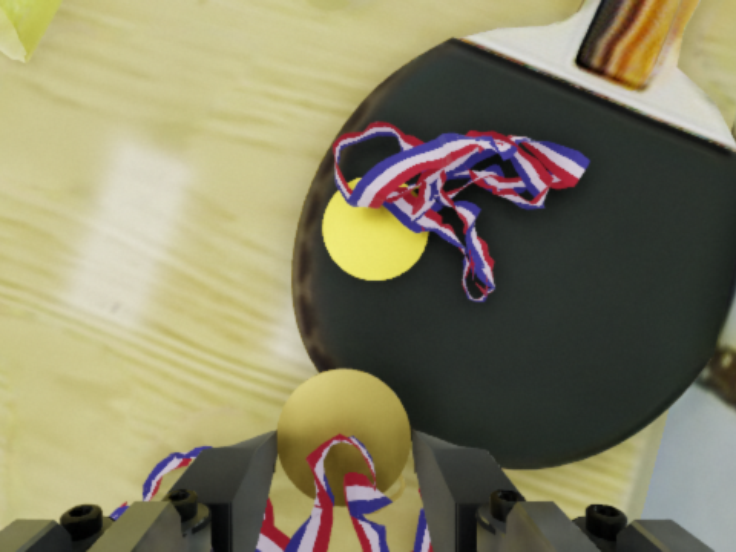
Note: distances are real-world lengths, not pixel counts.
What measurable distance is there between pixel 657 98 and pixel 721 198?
1.71 inches

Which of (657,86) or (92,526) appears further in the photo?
(657,86)

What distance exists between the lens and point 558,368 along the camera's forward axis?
0.173 m

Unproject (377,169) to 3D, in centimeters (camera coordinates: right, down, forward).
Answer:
(0.3, -3.2, 13.9)

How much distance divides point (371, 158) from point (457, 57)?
1.98 inches

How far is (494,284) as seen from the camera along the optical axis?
174mm

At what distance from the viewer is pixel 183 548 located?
0.064 meters

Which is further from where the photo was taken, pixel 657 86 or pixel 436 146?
pixel 657 86

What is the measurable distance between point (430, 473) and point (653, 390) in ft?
0.371

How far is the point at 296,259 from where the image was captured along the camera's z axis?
0.570ft

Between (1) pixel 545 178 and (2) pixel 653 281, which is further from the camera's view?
(2) pixel 653 281

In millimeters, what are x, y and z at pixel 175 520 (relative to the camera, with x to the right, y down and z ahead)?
(-26, 33, 61)

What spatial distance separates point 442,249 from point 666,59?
0.111m

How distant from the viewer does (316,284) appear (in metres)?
0.173

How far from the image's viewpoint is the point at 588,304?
17.5cm

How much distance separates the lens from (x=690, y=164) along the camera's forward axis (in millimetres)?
178

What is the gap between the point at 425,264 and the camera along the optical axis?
17.4 cm

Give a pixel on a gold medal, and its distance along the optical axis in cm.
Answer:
(376, 417), 13.5 cm
